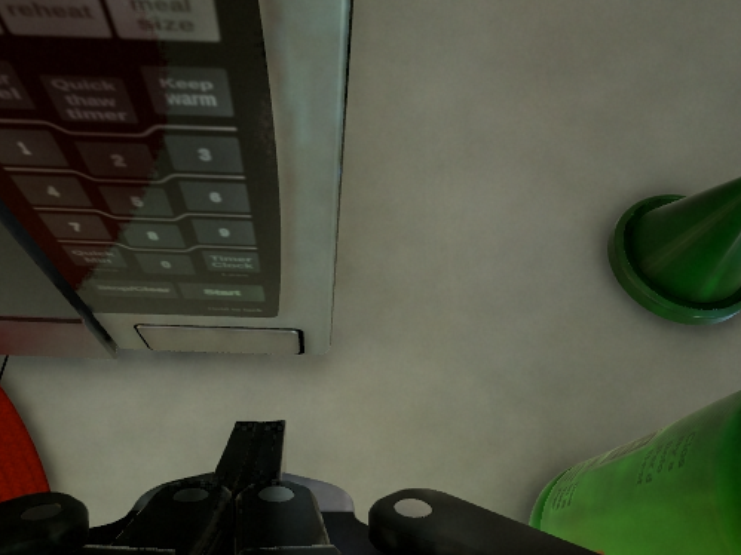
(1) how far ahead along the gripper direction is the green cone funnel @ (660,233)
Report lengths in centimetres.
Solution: 15.9 centimetres more.
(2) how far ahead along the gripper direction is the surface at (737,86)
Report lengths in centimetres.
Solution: 24.1 centimetres more.
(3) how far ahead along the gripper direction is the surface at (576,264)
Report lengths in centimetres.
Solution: 18.0 centimetres more.
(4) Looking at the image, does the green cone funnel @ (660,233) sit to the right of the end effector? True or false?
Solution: True.
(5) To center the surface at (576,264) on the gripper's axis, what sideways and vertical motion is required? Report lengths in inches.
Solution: Move 5.7 inches to the right and 1.4 inches up.
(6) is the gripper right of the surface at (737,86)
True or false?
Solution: False.
